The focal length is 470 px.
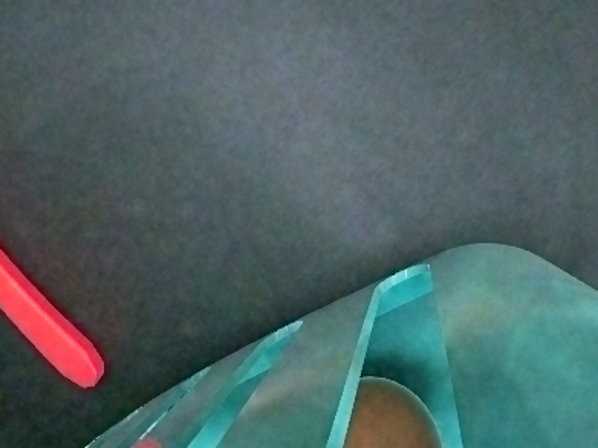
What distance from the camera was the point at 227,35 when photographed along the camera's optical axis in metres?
0.095

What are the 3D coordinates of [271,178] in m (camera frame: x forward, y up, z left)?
(0.105, 0.010, 0.006)

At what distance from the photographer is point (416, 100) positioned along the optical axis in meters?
0.093

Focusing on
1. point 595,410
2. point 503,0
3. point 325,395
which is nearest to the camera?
point 595,410

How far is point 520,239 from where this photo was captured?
0.100m

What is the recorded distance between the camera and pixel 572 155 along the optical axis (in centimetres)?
9.1

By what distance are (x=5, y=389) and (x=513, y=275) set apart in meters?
0.184

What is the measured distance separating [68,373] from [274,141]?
9.9cm

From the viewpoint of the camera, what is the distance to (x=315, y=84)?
0.096m

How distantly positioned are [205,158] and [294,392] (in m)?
0.062

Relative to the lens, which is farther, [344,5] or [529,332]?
[344,5]

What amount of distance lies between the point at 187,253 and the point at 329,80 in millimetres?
54

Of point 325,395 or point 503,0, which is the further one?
point 503,0

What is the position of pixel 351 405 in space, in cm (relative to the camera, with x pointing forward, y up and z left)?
(5.3, -2.2, -0.6)

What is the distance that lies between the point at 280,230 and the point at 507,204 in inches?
2.07

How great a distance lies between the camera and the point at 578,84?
85 millimetres

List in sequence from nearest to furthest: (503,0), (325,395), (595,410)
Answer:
1. (595,410)
2. (325,395)
3. (503,0)

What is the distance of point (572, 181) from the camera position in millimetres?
93

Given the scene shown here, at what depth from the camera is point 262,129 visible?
0.333 feet

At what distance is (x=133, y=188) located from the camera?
4.41 inches

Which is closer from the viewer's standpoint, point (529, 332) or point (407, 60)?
point (529, 332)

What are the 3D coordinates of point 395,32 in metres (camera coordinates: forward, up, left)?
(0.089, 0.039, -0.018)

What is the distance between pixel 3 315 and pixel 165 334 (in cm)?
6.6
